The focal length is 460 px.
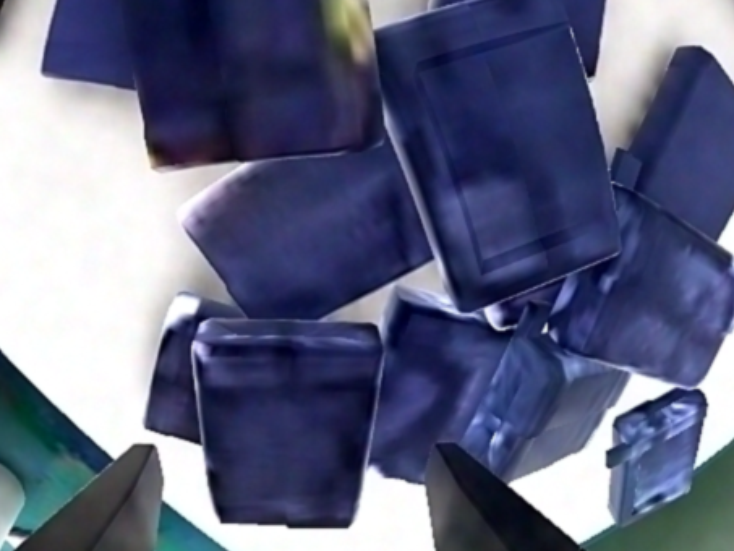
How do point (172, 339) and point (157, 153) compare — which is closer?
point (157, 153)

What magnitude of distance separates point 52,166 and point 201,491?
9.9cm

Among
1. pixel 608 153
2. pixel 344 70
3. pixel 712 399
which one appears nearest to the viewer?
pixel 344 70

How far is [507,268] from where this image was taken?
73 mm

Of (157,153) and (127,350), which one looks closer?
(157,153)

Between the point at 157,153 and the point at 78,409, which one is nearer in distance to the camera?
the point at 157,153

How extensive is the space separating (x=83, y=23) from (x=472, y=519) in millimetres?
104

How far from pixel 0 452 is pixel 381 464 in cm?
12.4

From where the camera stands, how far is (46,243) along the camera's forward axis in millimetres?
87

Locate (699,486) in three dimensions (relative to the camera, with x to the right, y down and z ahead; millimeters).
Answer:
(169, 91, 169)

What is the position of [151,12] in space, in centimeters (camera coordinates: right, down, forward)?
(-2.7, -3.7, 5.1)

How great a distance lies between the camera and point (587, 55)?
0.075 metres

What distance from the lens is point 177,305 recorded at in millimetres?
88

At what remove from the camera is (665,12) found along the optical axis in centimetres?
8.6

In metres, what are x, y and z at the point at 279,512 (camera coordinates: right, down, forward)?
(-0.018, 0.051, 0.088)

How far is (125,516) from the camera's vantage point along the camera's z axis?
0.054 meters

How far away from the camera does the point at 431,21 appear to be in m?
0.058

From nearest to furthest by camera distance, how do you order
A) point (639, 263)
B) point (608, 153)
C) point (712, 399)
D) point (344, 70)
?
1. point (344, 70)
2. point (639, 263)
3. point (608, 153)
4. point (712, 399)

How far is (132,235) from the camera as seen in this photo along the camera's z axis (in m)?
0.090

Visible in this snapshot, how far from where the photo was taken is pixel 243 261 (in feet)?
0.269

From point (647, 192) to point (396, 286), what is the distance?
6.0cm

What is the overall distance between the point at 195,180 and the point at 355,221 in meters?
0.035

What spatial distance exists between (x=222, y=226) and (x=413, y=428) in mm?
62
